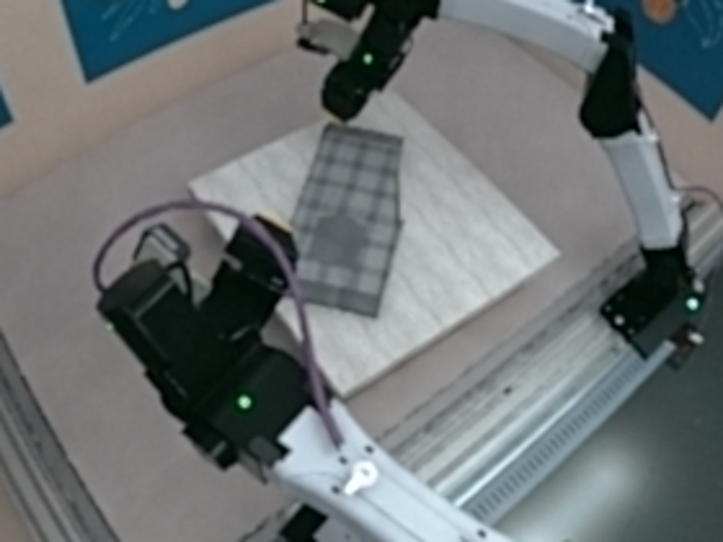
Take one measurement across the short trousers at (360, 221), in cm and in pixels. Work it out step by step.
Real size ≈ 14.2 cm
Edges: (297, 204), (399, 232)
Apparent size = √((399 − 297)² + (232 − 204)²) = 106 px
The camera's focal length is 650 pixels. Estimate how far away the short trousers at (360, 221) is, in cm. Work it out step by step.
Distance = focal length × real size ÷ apparent size = 650 × 14.2 ÷ 106 = 87.1 cm
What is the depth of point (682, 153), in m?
1.06
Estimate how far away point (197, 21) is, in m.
0.97
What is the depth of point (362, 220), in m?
0.84
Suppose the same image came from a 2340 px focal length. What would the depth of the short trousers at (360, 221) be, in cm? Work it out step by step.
Distance = focal length × real size ÷ apparent size = 2340 × 14.2 ÷ 106 = 313.5 cm
